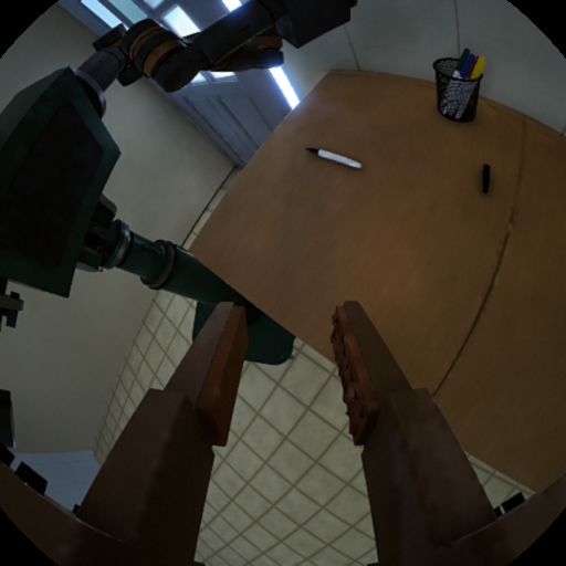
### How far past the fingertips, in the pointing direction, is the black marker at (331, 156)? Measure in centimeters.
39.0

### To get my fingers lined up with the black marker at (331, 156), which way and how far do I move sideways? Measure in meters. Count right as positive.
+0.073

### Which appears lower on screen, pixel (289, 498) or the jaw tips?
pixel (289, 498)

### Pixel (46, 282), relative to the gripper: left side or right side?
left

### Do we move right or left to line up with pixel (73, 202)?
left

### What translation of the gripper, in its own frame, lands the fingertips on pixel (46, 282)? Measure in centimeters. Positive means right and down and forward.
(-37.8, +7.1, +17.8)

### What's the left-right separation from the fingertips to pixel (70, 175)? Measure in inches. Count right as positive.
-14.0

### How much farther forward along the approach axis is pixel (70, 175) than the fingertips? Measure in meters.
0.256

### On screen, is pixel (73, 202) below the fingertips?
no

